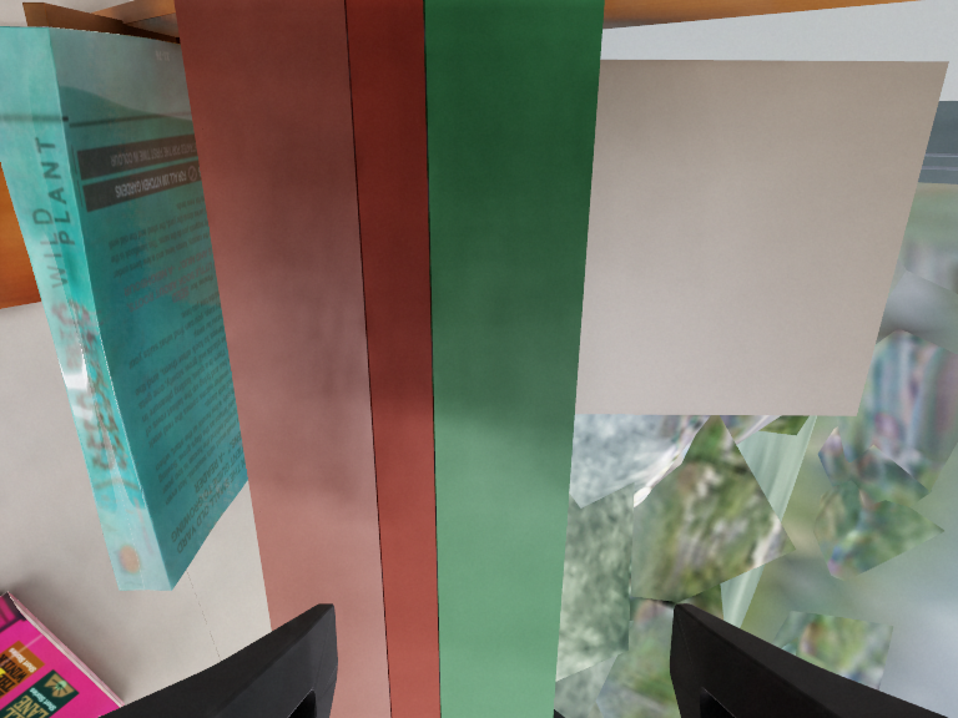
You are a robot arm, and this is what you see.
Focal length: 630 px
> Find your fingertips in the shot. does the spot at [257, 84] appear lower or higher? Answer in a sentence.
In the shot, the spot at [257, 84] appears higher than the fingertips.
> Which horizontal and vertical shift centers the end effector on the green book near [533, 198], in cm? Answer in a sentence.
It needs 0.5 centimetres to the right and 7.6 centimetres up.
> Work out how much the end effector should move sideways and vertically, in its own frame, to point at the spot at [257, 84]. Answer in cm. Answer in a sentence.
In the tool frame, pointing the fingers straight at the spot at [257, 84] calls for a shift of 4.1 centimetres to the left and 9.4 centimetres up.
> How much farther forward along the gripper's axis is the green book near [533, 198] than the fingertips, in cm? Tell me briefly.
Approximately 1.5 centimetres.
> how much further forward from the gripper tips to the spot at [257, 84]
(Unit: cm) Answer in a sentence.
That'd be 1.2 centimetres.
